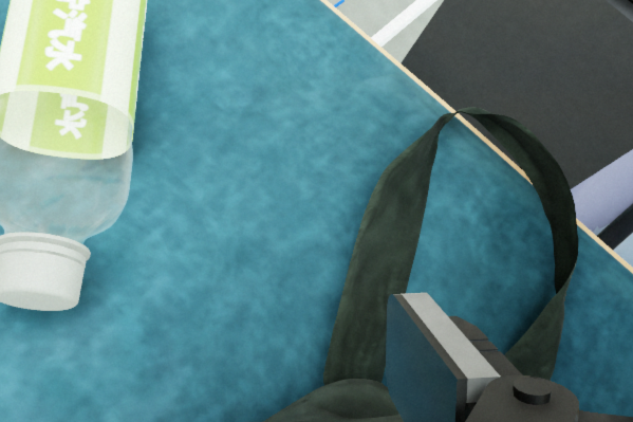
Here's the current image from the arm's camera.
<question>what depth is the clear plastic bottle at [88, 99] at
I need it in centimeters.</question>
<answer>Approx. 25.9 centimetres</answer>
<question>what depth is pixel [18, 417] at
I need it in centimeters.</question>
<answer>Approx. 26.8 centimetres</answer>
<question>what depth is pixel [178, 18] at
I need it in centimeters.</question>
<answer>Approx. 34.0 centimetres</answer>
<question>what depth is pixel [239, 243] at
I need it in centimeters.</question>
<answer>Approx. 30.3 centimetres</answer>
<question>Relative to where the hand is now, is the clear plastic bottle at [88, 99] left or right?</question>
<answer>Left</answer>
<question>How far is pixel [239, 243] laterally from where the fingertips are? I need it in centimeters.</question>
<answer>2.2 centimetres right</answer>
<question>Tell me the sideways offset of pixel [18, 417] relative to the end effector. I need it in centimeters.</question>
<answer>6.0 centimetres left</answer>
